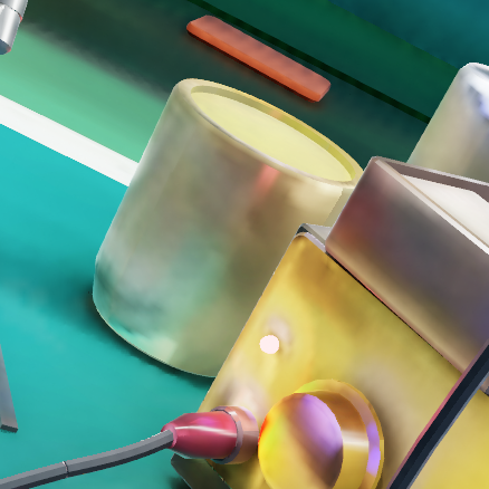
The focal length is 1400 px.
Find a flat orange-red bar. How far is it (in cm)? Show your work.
Pixel: (262, 60)
Edges: (193, 21), (324, 94)
Apparent size = √((324 − 193)² + (94 − 21)²) = 150 px
Physical size ≈ 11.5 cm
Distance = focal length × physical size ÷ apparent size = 1400 × 11.5 ÷ 150 = 107.3 cm
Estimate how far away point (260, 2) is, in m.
1.322
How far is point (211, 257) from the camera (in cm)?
49.3
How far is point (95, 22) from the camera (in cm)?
95.7
